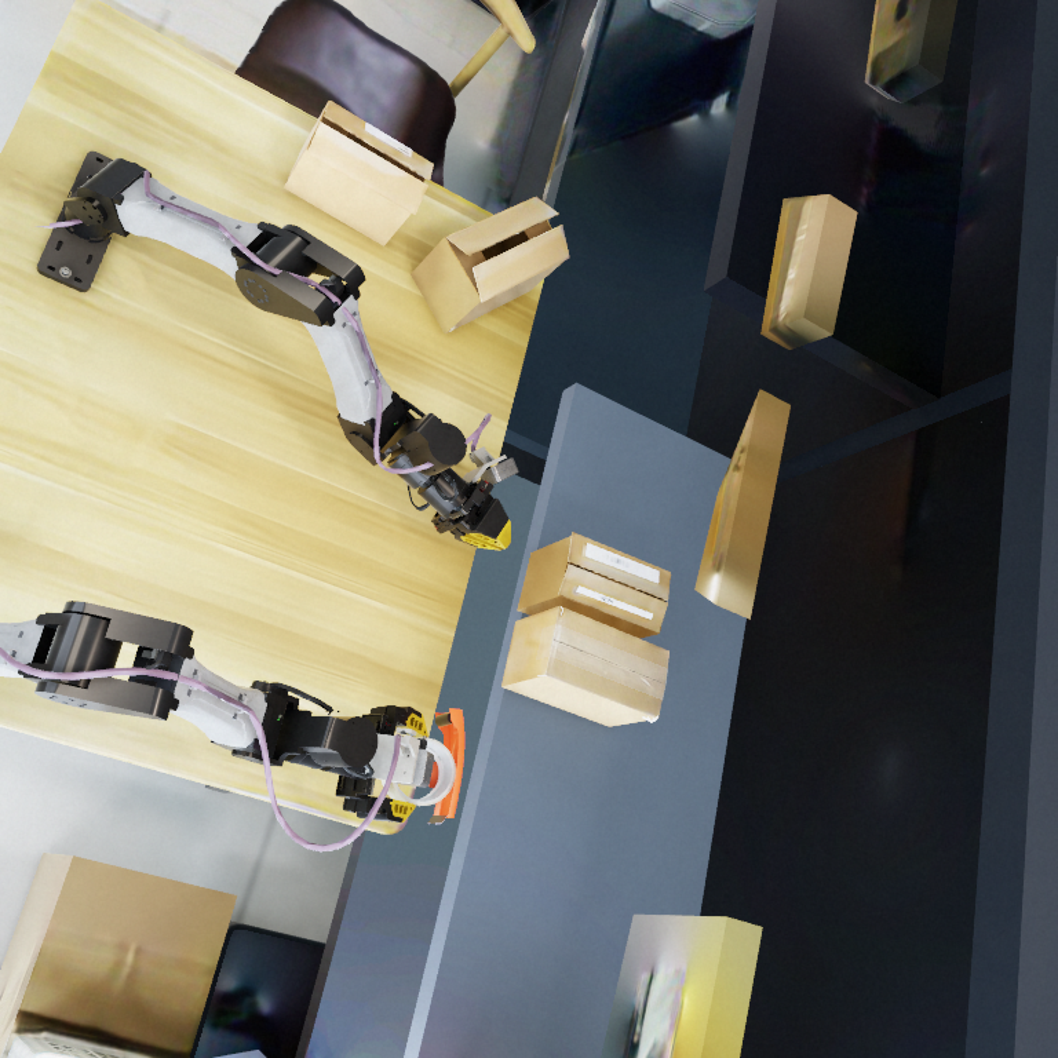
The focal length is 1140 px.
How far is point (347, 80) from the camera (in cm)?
216.0
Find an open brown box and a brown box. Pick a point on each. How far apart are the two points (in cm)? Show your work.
Open brown box: pixel (452, 291), depth ~ 172.3 cm
Brown box: pixel (609, 668), depth ~ 158.5 cm
Gap in the image plane ~ 59.7 cm
Depth gap = 172.3 - 158.5 = 13.8 cm
Distance = sqrt(gap in the image plane**2 + depth gap**2) = sqrt(59.7**2 + 13.8**2) = 61.3 cm
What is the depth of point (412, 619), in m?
1.653
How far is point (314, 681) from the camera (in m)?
1.560
